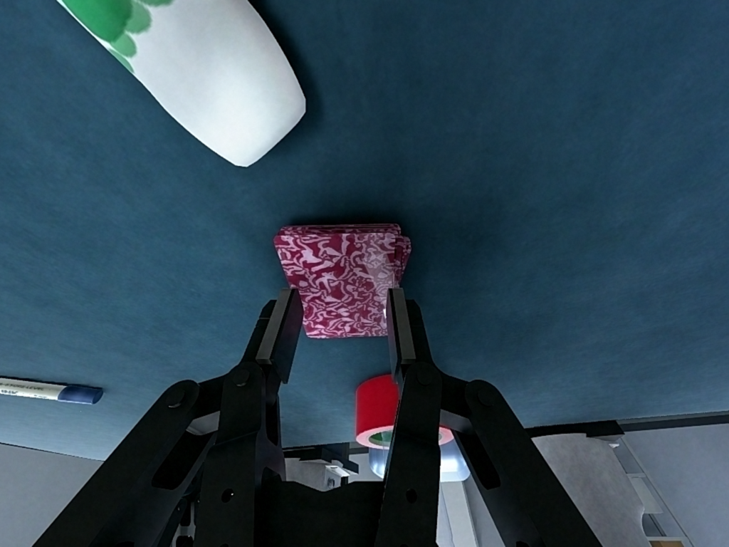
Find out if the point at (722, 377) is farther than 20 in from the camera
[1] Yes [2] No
2
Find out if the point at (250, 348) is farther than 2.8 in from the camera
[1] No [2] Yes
2
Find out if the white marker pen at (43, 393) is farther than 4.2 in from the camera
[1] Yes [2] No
1
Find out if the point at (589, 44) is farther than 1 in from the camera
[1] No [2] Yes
2
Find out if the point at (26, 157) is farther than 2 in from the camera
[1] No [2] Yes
2
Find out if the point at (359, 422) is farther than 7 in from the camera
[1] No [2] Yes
2
